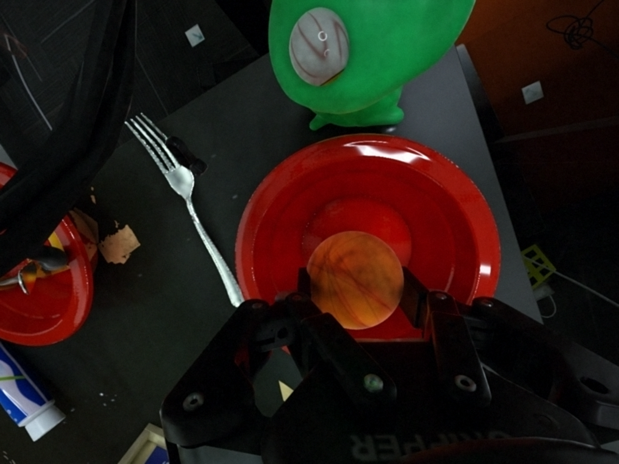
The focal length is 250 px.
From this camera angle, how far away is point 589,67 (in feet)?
2.411

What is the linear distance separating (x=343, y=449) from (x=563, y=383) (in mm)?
71

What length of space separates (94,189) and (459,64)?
13.15 inches

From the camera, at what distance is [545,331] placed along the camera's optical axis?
0.309ft

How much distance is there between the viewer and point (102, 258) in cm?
26.4

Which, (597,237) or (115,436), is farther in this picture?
(597,237)

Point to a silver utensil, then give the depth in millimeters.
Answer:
[180, 175], 225 millimeters

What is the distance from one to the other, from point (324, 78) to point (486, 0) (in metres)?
1.027

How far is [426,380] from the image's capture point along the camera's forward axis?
0.077 metres

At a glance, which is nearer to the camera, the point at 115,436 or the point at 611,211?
the point at 115,436

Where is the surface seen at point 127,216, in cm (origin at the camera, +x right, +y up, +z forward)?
(-18.1, 1.5, 24.7)

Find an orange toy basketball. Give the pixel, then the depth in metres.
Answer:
(366,294), 0.129 metres

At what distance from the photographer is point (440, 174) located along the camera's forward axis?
14.6 centimetres

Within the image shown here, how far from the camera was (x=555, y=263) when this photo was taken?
88.3 cm

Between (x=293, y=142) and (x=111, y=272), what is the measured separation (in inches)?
9.39

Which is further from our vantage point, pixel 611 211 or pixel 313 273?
pixel 611 211

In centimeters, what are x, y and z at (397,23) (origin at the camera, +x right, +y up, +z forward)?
(3.1, 7.2, 8.7)

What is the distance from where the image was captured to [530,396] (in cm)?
7.2

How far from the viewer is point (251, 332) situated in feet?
0.326
